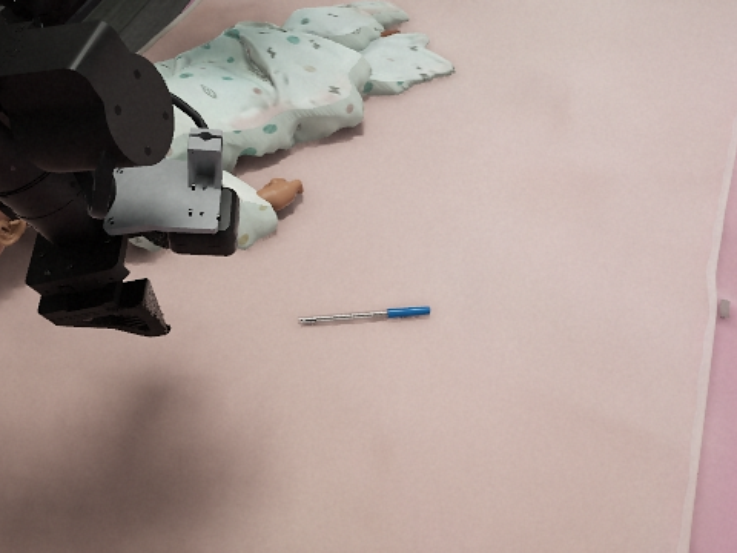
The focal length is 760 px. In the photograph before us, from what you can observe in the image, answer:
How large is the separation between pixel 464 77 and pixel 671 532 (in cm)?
55.9

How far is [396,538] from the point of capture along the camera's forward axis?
611 mm

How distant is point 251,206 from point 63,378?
0.755ft

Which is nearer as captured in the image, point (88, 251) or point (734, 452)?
point (88, 251)

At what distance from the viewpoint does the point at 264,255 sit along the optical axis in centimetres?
75.9

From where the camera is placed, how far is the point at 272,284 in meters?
0.740

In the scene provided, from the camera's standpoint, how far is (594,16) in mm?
988

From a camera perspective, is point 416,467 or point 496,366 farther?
point 496,366

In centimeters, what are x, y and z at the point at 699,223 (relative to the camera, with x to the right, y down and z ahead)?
(35.6, -5.7, 79.9)

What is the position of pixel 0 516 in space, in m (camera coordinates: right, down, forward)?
(-0.289, 0.189, 0.613)

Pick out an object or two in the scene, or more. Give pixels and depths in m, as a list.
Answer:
- baby doll (317, 72): 0.833 m
- stick thermometer (333, 317): 0.714 m

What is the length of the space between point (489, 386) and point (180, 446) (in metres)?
0.274

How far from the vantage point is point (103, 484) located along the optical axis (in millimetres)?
629

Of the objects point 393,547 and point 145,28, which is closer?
point 393,547

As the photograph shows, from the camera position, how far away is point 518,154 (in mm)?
846

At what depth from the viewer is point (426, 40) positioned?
3.091 ft

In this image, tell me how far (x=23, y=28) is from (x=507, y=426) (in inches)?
18.85

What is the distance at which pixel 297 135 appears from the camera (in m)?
0.835
